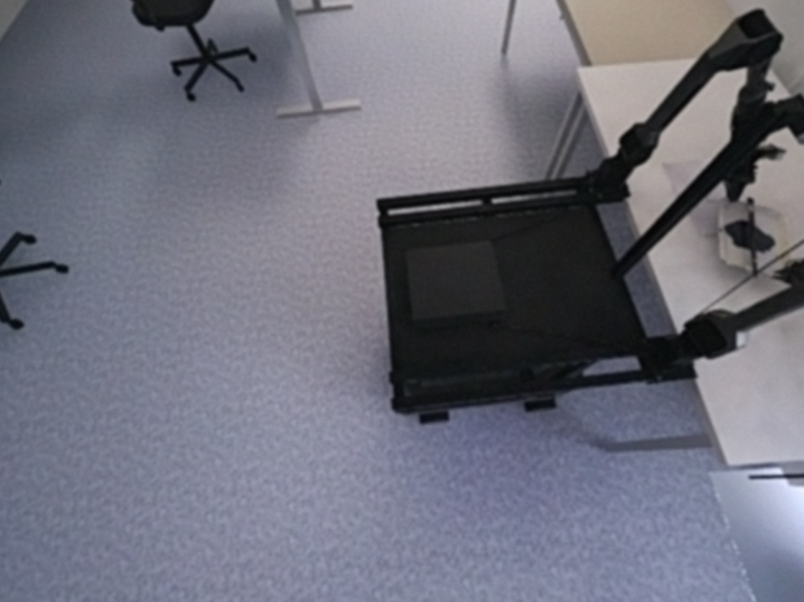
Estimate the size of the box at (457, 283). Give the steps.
Physical size ≈ 25.9 cm
Endpoints: (409, 289), (500, 279)
Size in pixels = √((500 - 409)² + (289 - 279)²) = 92 px
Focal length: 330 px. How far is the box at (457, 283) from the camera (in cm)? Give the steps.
Distance = focal length · physical size / size in pixels = 330 · 25.9 / 92 = 92.9 cm
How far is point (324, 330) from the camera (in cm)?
174.0
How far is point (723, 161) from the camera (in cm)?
61.0
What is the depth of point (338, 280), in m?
1.850
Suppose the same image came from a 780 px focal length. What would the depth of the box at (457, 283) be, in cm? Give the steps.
Distance = focal length · physical size / size in pixels = 780 · 25.9 / 92 = 219.6 cm
